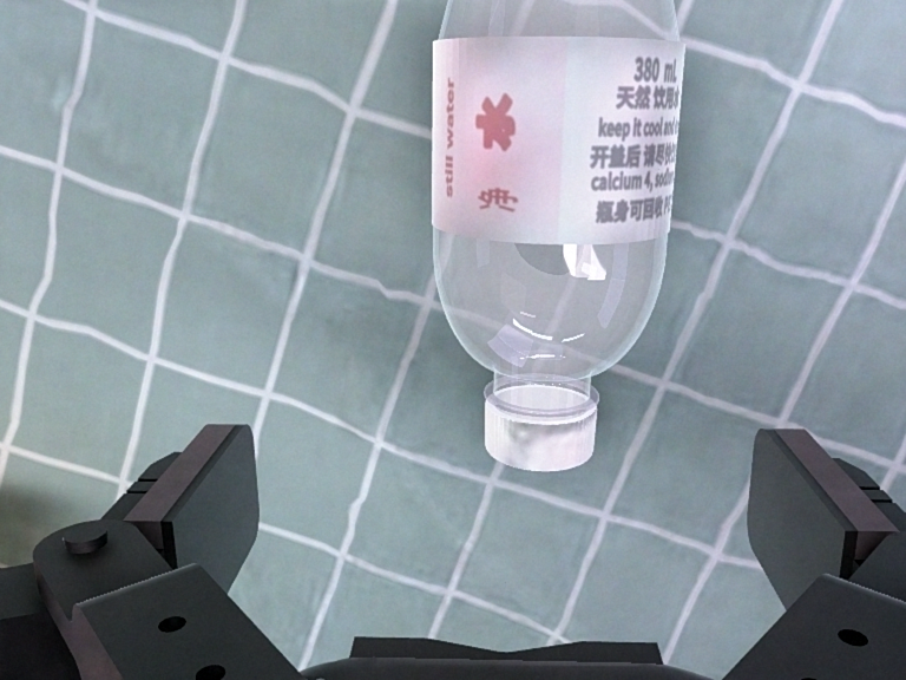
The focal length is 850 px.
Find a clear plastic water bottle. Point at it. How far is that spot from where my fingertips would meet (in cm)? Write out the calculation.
Where the fingertips would meet: at (500, 463), depth ≈ 15.2 cm
Clear plastic water bottle: at (580, 274), depth ≈ 19.2 cm
Forward = object depth − fingertip depth = 19.2 − 15.2 = 4.0 cm
Right of the fingertips ≈ 2.0 cm
Down from the fingertips ≈ -3.7 cm
Distance = √(forward² + right² + down²) = √(4.0² + 2.0² + (-3.7)²) = 5.8 cm
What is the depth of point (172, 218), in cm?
25.2
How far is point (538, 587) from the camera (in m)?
0.28
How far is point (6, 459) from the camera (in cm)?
27.5
